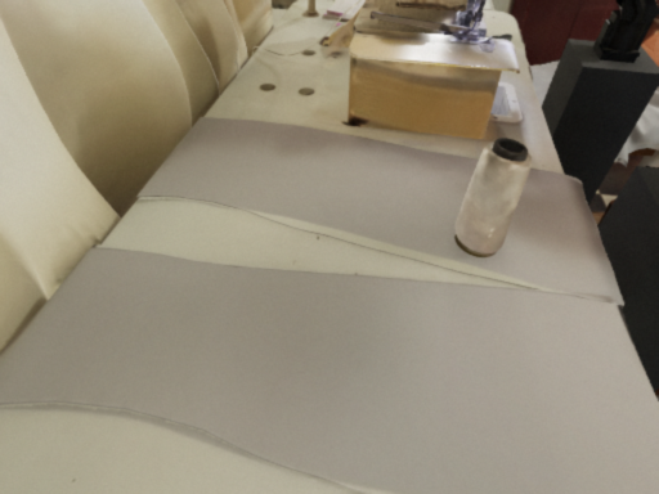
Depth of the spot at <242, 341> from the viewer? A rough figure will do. 0.37 m.
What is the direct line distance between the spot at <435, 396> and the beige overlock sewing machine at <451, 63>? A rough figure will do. 0.41 m.
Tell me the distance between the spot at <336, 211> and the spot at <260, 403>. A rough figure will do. 0.24 m.
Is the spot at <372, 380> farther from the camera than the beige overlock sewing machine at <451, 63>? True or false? False.
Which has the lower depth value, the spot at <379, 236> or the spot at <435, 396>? The spot at <435, 396>.
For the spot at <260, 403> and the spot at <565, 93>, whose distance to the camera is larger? The spot at <565, 93>.
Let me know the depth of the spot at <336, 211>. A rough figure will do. 0.49 m.
